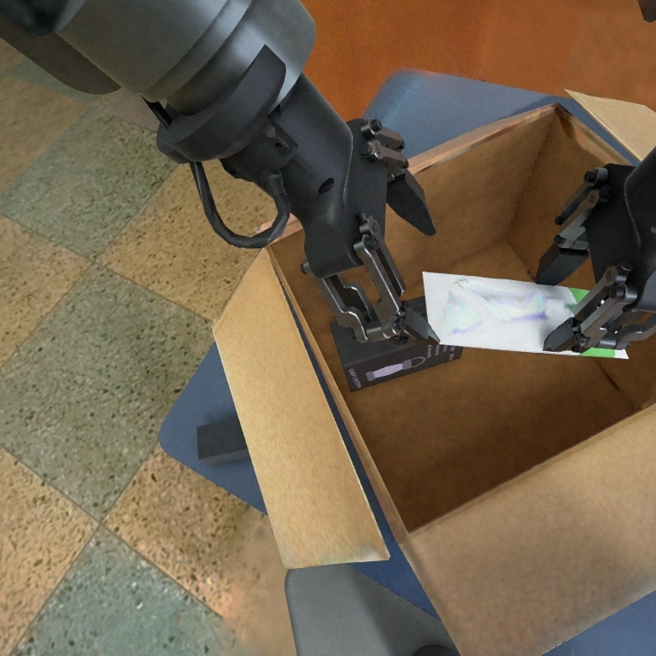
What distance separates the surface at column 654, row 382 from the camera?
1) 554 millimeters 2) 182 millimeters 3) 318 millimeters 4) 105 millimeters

1) 554 millimeters

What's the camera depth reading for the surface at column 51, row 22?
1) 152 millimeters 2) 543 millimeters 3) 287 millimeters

1) 152 millimeters

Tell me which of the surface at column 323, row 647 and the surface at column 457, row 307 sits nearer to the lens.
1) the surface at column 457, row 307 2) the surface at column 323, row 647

1) the surface at column 457, row 307

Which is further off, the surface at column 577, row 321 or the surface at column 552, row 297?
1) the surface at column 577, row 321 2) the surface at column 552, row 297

2) the surface at column 552, row 297

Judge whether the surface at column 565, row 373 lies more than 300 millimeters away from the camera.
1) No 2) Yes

2) Yes

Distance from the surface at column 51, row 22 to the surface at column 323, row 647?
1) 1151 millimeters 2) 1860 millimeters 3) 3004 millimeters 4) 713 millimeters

1) 1151 millimeters

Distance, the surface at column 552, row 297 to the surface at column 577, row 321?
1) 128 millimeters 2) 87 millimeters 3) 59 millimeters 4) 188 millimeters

3) 59 millimeters

